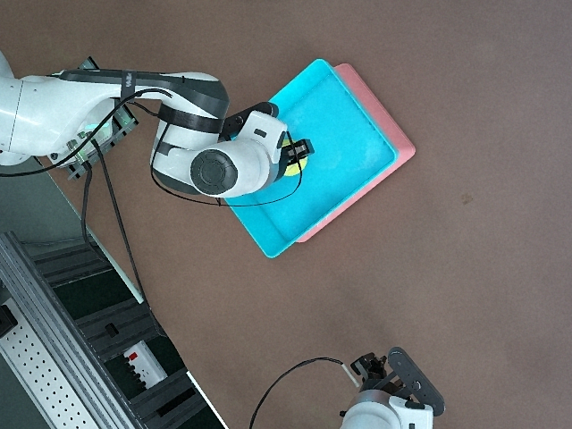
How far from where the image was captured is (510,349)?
1.769m

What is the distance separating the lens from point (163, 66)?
6.422 feet

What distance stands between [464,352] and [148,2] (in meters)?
1.018

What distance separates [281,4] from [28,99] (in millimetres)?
728

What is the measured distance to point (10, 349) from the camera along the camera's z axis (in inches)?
84.70

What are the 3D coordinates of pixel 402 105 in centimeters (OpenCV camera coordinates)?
(23.7, -22.1, 179.1)

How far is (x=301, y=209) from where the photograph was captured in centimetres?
176.9

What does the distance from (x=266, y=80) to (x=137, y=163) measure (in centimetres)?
36.3

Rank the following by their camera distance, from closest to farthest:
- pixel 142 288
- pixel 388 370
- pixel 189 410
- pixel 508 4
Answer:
pixel 508 4
pixel 388 370
pixel 142 288
pixel 189 410

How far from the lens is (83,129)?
1.928 m

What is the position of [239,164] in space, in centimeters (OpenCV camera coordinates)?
(-6.9, -7.4, 131.7)

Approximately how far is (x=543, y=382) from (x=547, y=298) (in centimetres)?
16.8

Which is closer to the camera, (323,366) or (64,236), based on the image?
(323,366)

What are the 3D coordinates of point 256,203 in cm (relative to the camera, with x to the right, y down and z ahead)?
(-5.9, -2.3, 179.3)

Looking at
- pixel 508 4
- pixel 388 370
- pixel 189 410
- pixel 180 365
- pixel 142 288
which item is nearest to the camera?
pixel 508 4

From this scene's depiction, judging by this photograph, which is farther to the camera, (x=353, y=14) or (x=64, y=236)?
(x=64, y=236)

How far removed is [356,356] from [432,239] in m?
0.301

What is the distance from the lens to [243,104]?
1904mm

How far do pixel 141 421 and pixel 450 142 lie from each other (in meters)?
0.985

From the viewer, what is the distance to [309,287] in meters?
1.896

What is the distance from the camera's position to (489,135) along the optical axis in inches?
68.50

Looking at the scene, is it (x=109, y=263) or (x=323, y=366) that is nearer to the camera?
(x=323, y=366)

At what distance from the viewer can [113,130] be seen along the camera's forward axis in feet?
6.621
